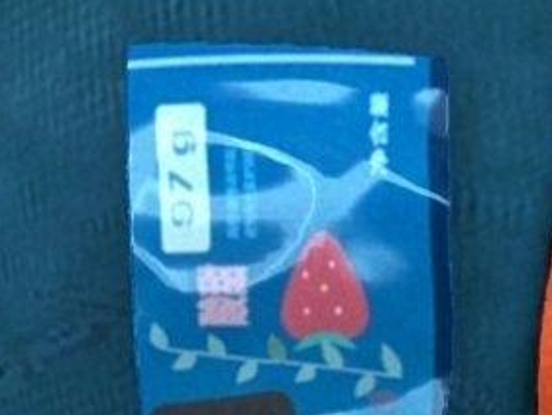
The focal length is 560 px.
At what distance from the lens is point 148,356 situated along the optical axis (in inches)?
3.59

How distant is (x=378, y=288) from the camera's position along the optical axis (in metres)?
0.092

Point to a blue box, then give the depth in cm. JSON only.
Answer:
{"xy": [262, 284], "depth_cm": 9.1}

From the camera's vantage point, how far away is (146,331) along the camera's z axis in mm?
91

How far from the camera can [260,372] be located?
92 millimetres

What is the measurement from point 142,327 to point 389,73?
5.9cm

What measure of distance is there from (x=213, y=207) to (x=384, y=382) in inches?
1.65

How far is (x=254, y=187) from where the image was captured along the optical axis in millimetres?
92

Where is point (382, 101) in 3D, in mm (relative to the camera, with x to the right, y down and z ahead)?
(18, -18, 92)

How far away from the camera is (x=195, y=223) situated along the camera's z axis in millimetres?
93

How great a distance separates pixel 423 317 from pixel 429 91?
39 millimetres

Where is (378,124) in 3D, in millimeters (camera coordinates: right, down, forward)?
(17, -14, 92)

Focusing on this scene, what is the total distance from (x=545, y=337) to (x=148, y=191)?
102mm

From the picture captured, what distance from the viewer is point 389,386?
0.093 metres

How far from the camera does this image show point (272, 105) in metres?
0.092
